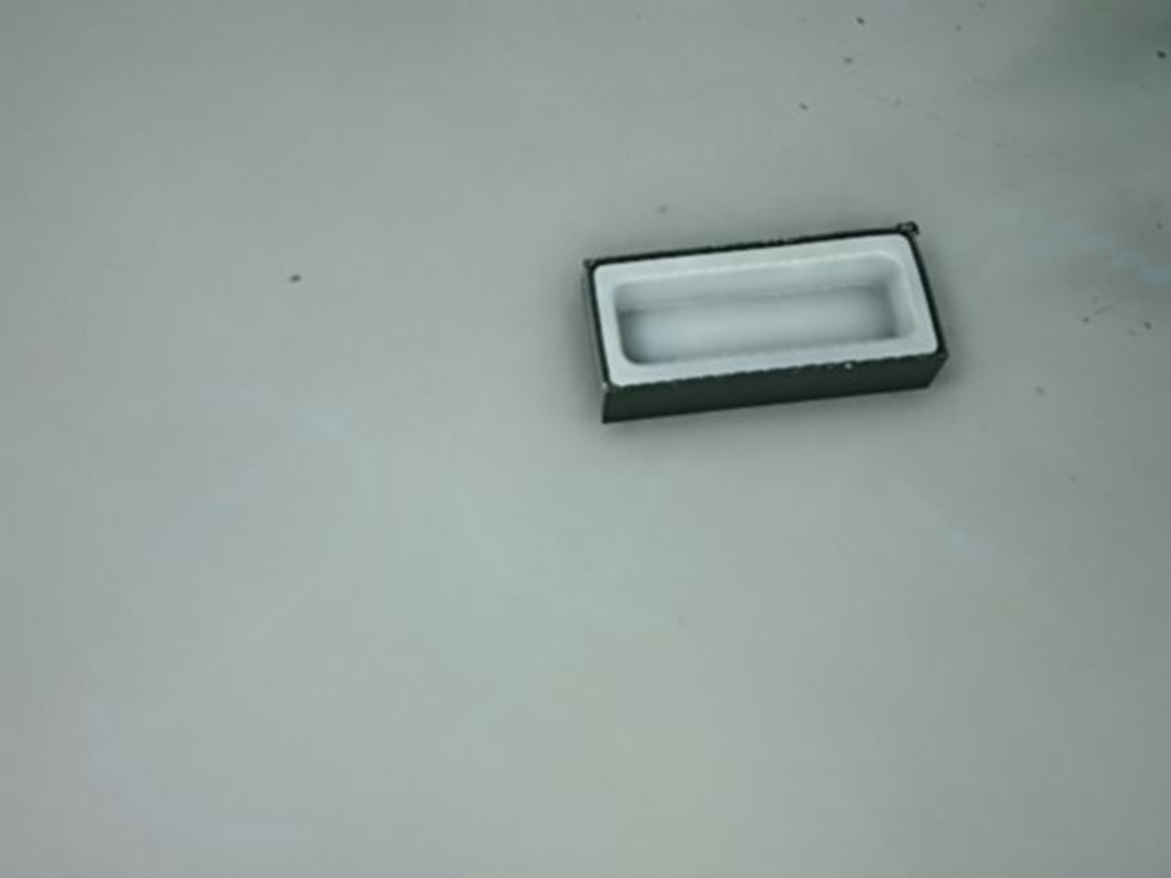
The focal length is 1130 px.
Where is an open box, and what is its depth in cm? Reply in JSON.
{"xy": [710, 297], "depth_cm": 36.7}
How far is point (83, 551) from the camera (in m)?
0.332
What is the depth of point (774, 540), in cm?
34.1
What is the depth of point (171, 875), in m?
0.298
